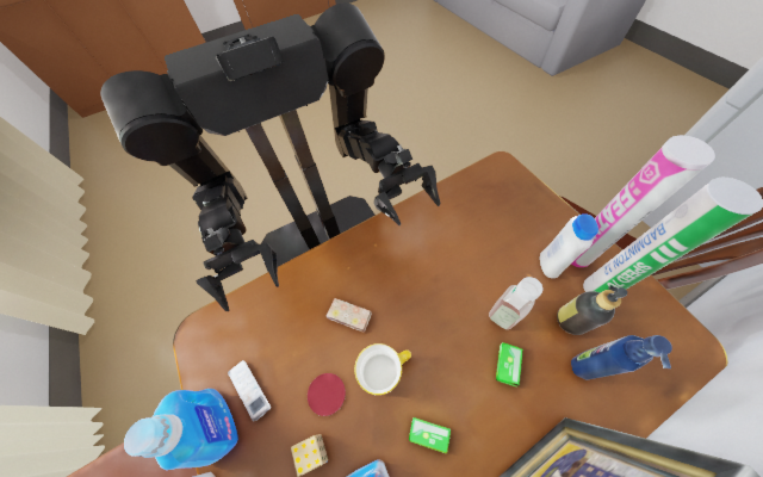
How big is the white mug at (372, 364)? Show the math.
True span ≈ 10.2 cm
Edge pixels: (357, 357), (400, 377)
Apparent span = √((400 − 357)² + (377 − 357)²) = 47 px
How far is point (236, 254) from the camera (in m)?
0.59
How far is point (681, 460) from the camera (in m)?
0.39
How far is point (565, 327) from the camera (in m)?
0.74
